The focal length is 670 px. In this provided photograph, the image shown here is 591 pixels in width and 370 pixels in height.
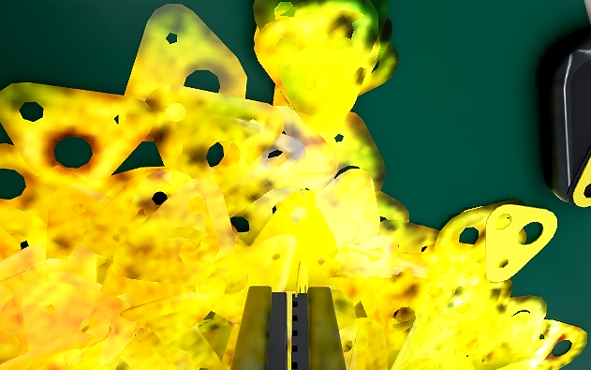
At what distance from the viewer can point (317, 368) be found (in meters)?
0.11

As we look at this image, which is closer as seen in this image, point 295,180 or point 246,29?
point 246,29

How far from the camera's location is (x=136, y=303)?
155mm

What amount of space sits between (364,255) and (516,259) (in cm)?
4.8

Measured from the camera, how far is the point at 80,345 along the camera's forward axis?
0.15 m

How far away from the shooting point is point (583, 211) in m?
0.19

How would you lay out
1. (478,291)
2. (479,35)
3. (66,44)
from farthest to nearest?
(478,291) → (479,35) → (66,44)

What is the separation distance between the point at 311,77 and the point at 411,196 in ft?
0.15

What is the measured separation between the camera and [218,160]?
0.15 meters

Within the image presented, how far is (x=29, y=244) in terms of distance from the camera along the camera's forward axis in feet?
0.47

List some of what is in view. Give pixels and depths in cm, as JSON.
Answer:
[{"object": "yellow triangular plate", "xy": [302, 274], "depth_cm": 13.8}]

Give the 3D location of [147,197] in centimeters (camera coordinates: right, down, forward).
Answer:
(-3.2, 0.3, 14.4)

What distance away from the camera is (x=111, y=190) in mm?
144

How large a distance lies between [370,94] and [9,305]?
91 mm

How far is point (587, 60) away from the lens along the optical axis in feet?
0.49

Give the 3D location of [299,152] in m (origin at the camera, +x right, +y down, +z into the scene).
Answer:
(0.001, -0.007, 0.150)

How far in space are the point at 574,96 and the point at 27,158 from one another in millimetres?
121

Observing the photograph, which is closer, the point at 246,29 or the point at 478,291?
the point at 246,29
